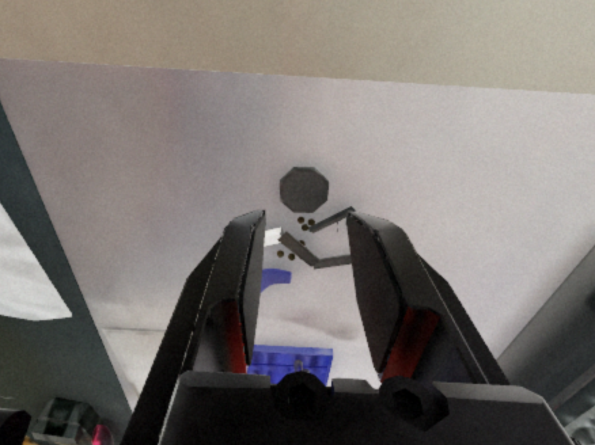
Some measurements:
<question>Edge to edge, how wide is the dark grey cover at pixel (303, 187)?</question>
<answer>0.021 meters</answer>
<question>For this photo, is the white sheet at pixel (8, 292) or the dark grey cover at pixel (303, 187) closer to the camera?
(A) the dark grey cover (B) the white sheet</question>
<answer>A</answer>
